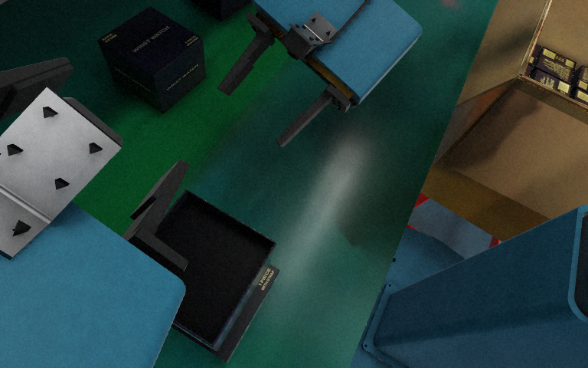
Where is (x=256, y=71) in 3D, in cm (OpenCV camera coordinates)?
(-5.9, -17.8, 55.3)

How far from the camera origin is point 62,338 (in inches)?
4.01

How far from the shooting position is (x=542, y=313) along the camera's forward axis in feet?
1.222

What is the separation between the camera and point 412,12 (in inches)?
27.03

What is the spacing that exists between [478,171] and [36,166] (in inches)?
27.44

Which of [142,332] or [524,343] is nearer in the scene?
[142,332]

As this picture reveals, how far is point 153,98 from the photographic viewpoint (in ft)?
1.540

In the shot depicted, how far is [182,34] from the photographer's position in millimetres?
465

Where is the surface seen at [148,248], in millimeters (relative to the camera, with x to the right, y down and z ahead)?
(-63, 28, 150)

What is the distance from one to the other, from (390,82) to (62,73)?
0.509 m

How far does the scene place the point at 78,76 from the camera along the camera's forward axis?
1.630 feet

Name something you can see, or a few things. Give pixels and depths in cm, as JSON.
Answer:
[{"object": "dark navy box", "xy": [143, 63], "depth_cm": 43.2}, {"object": "packed black box", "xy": [560, 65], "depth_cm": 89.4}]

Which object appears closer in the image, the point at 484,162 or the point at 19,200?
the point at 19,200

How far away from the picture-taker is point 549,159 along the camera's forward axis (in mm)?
583

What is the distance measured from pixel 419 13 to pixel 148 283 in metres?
0.736

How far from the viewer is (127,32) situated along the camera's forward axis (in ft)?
1.481

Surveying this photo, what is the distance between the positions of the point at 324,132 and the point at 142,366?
0.436 meters

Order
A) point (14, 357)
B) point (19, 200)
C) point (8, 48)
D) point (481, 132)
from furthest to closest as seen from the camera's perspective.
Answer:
point (481, 132) → point (8, 48) → point (19, 200) → point (14, 357)
